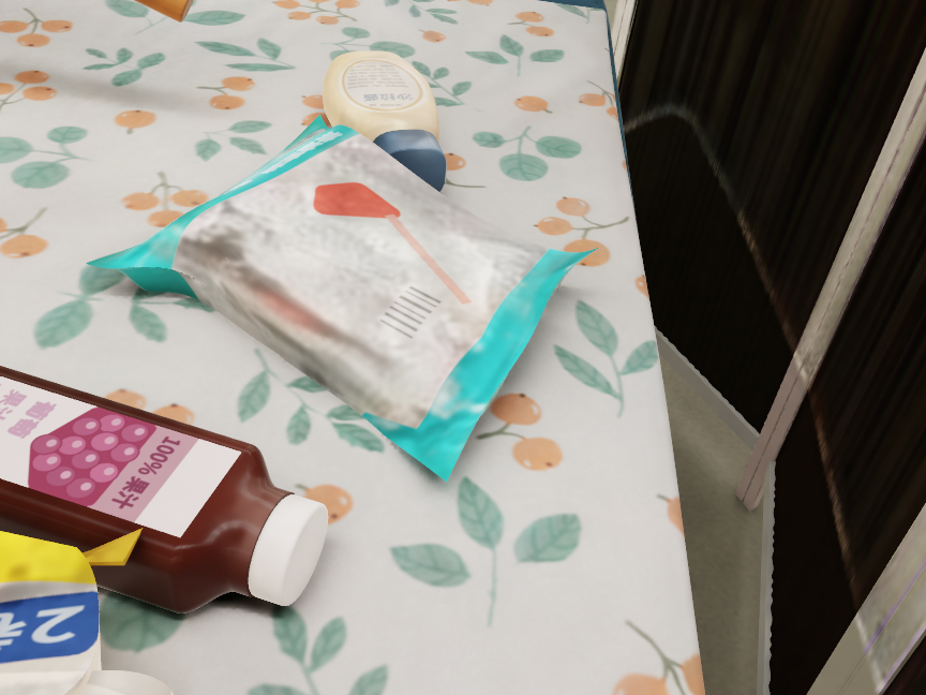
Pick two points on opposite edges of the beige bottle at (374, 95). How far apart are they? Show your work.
Actual span ≈ 7.3 cm
Opposite edges: (322, 94), (434, 98)
Span in the image = √((434 − 322)² + (98 − 94)²) = 112 px
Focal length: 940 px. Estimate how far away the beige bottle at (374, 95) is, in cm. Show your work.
Distance = focal length × actual span / span in the image = 940 × 7.3 / 112 = 61.3 cm
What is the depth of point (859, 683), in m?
0.787
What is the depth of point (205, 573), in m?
0.341
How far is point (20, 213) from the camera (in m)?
0.524
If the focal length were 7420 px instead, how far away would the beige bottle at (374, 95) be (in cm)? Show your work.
Distance = focal length × actual span / span in the image = 7420 × 7.3 / 112 = 483.6 cm
